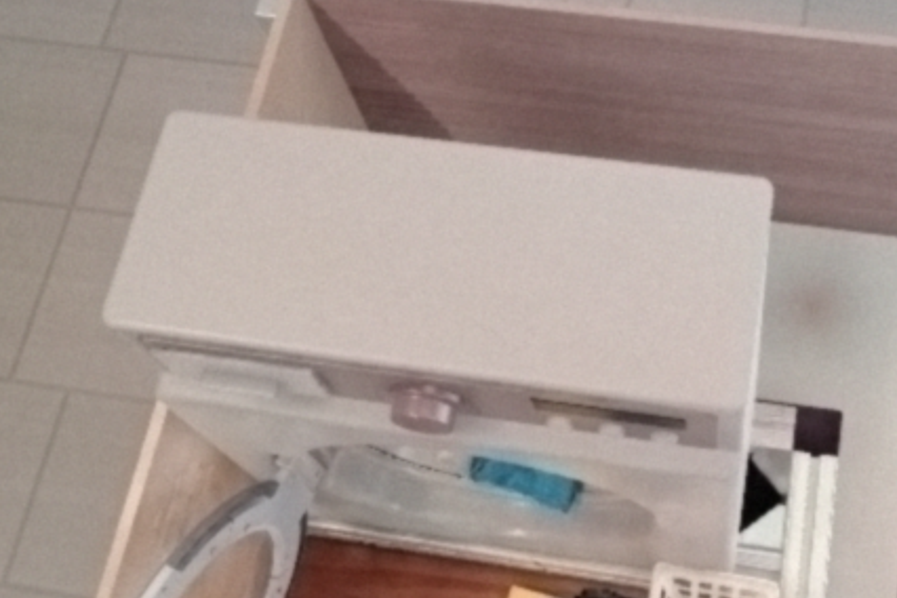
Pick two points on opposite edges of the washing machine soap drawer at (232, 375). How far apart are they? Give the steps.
True span ≈ 10.4 cm
Edges: (166, 366), (330, 389)
Span in the image = √((330 − 166)² + (389 − 366)²) = 166 px
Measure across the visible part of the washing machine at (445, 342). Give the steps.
True span ≈ 38.2 cm
Edges: (105, 303), (755, 378)
Span in the image = √((755 − 105)² + (378 − 303)²) = 654 px
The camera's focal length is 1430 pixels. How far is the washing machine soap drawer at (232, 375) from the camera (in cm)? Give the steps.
Depth = focal length × true span / span in the image = 1430 × 10.4 / 166 = 89.6 cm
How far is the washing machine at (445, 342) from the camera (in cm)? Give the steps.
Depth = focal length × true span / span in the image = 1430 × 38.2 / 654 = 83.5 cm
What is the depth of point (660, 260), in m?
0.828
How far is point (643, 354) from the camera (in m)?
0.804
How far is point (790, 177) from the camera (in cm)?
134.4
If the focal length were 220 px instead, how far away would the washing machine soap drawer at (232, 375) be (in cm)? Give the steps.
Depth = focal length × true span / span in the image = 220 × 10.4 / 166 = 13.8 cm
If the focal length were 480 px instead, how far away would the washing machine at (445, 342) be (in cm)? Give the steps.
Depth = focal length × true span / span in the image = 480 × 38.2 / 654 = 28.0 cm
